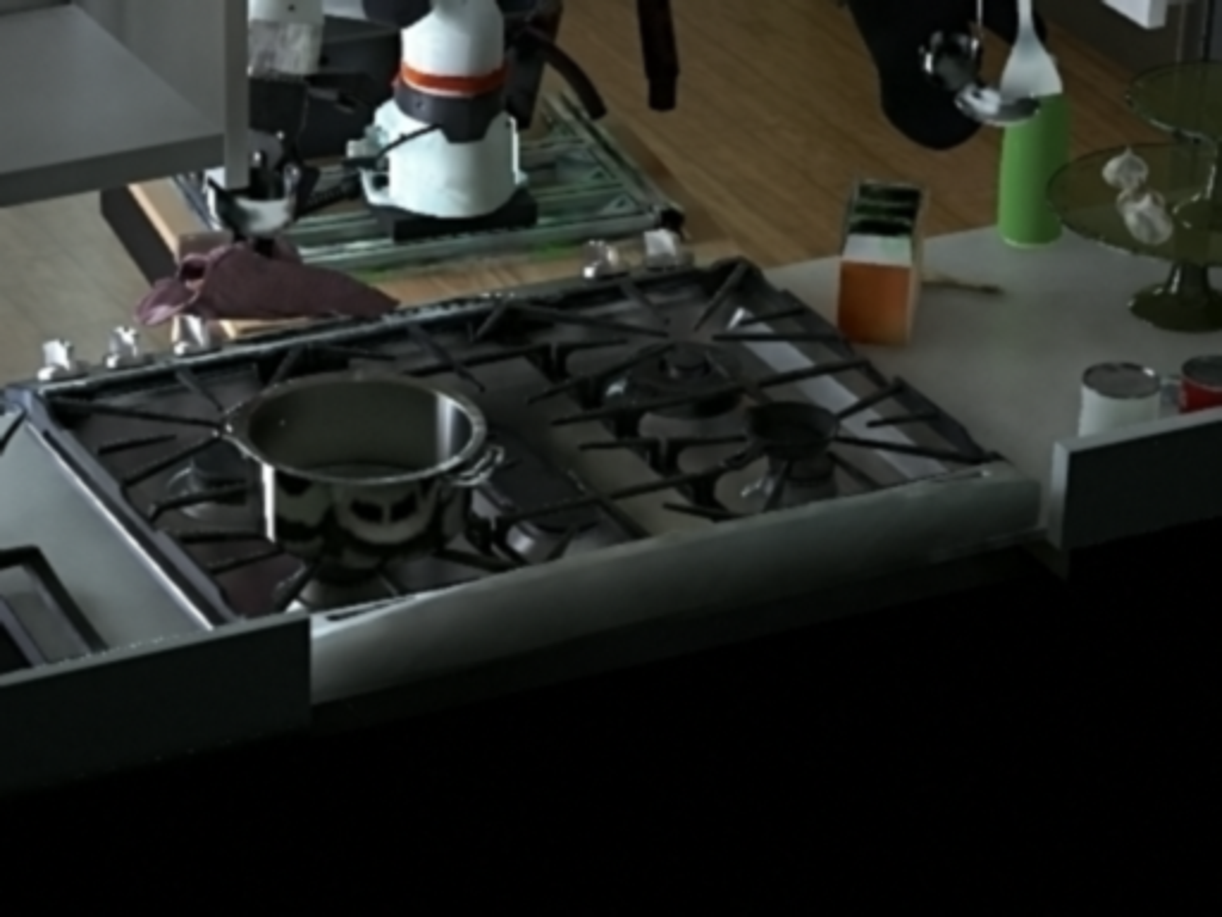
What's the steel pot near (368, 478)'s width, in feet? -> 0.7ft.
